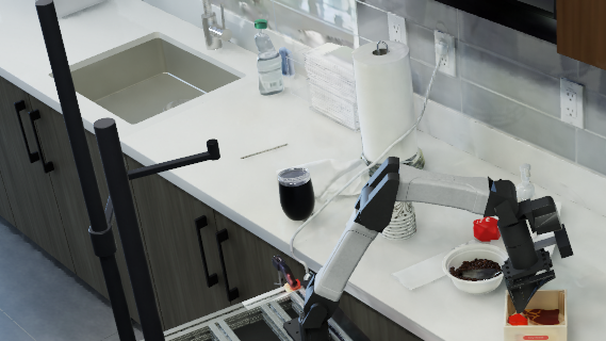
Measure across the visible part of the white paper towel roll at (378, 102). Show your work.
Actual size ≈ 14.5 cm
Edges: (356, 104), (414, 100)
Size in the image = √((414 - 356)² + (104 - 100)²) = 58 px
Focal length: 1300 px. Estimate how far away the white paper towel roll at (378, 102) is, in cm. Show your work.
Depth = focal length × actual size / size in the image = 1300 × 14.5 / 58 = 325.0 cm
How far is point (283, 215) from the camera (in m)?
3.26
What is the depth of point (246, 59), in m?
4.04
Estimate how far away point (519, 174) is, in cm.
330.2
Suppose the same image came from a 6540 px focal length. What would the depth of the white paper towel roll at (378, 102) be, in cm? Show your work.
Depth = focal length × actual size / size in the image = 6540 × 14.5 / 58 = 1635.0 cm
